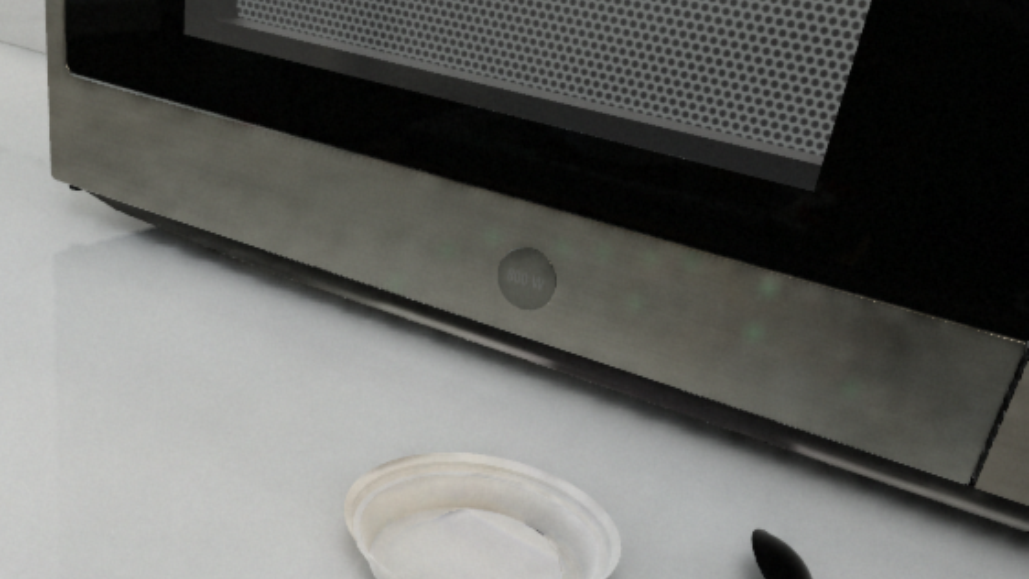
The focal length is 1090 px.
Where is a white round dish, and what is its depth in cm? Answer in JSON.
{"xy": [487, 521], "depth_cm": 39.2}
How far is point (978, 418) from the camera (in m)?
0.423
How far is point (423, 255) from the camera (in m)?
0.520
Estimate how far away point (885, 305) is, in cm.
42.5
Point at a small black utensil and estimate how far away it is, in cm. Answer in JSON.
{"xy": [784, 565], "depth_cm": 36.8}
